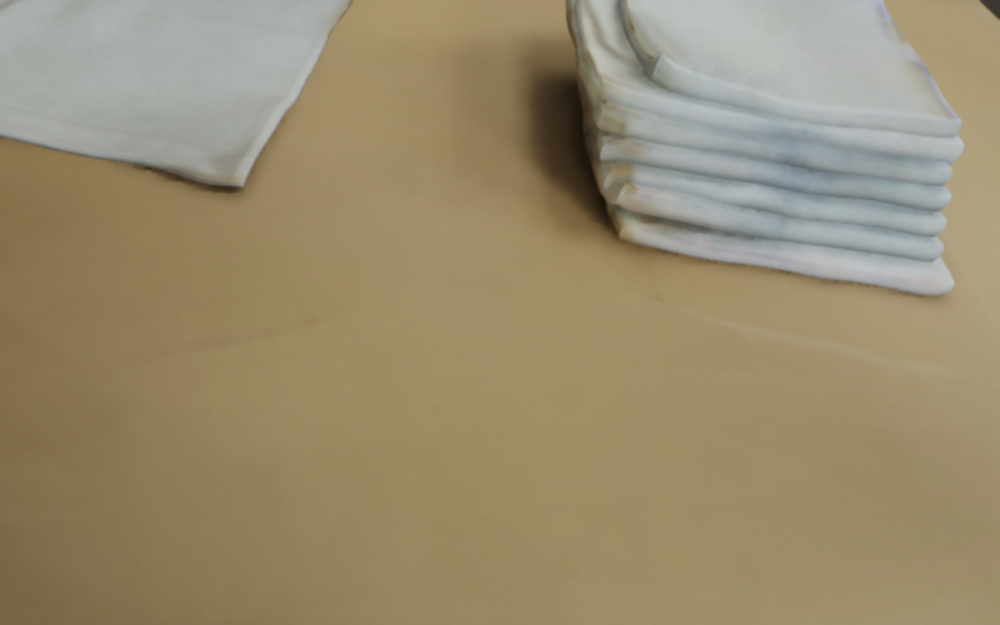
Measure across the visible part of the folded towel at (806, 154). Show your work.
Actual size ≈ 17.0 cm
Edge pixels: (592, 114), (947, 181)
Size in the image = √((947 − 592)² + (181 − 114)²) = 361 px
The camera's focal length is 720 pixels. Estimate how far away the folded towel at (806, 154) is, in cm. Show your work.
Depth = focal length × actual size / size in the image = 720 × 17.0 / 361 = 33.9 cm
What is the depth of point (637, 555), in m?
0.220
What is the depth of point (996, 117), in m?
0.524
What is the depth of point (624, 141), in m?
0.317
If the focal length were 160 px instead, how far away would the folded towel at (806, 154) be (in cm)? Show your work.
Depth = focal length × actual size / size in the image = 160 × 17.0 / 361 = 7.5 cm
